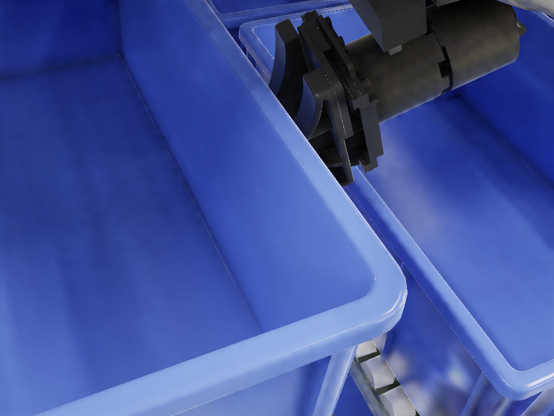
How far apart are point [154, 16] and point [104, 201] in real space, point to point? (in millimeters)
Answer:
158
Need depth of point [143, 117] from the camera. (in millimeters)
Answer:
612
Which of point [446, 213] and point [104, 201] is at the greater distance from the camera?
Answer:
point [446, 213]
